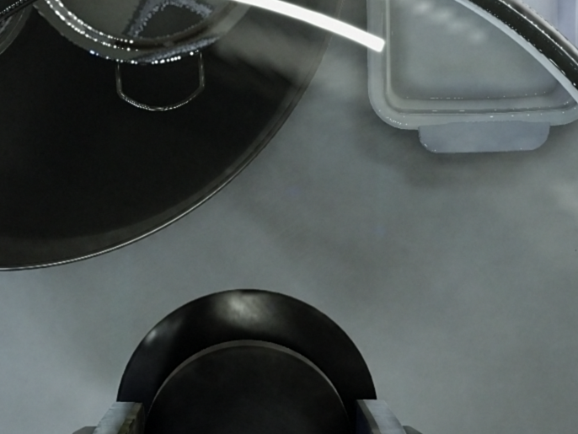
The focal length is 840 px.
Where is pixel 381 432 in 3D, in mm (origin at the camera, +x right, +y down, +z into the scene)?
(18, 42, 164)

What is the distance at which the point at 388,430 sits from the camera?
16.6cm

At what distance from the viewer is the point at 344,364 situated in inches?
7.78

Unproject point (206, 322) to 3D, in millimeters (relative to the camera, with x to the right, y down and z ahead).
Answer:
(-19, 25, 195)

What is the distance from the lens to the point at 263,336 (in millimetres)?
194

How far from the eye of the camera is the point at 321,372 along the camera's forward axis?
0.182 meters

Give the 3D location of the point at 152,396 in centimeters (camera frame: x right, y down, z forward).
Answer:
(-3.2, 4.2, 19.4)

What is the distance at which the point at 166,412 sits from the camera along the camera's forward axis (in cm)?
17.6

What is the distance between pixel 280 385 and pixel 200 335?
0.028m

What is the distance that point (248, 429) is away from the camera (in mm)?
175

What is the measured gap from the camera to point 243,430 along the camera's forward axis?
175 mm

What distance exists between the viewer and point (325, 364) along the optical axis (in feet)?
0.644

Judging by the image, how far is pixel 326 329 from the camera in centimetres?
19.7
